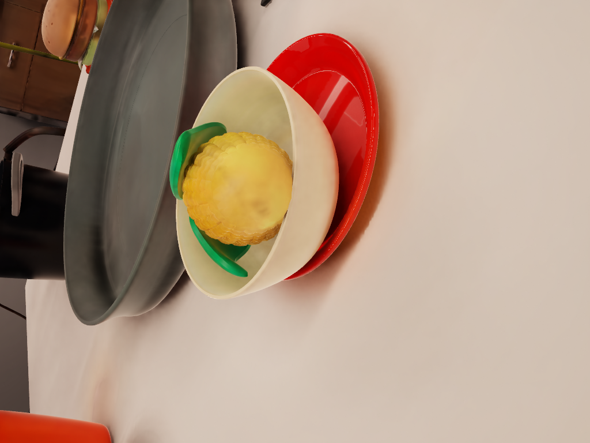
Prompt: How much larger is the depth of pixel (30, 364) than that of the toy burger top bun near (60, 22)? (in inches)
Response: 7.6 inches

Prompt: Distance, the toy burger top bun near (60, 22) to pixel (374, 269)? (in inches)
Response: 17.4 inches

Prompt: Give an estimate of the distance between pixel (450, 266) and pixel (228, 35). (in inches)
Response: 7.0 inches

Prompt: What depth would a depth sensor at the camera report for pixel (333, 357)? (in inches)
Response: 7.4 inches

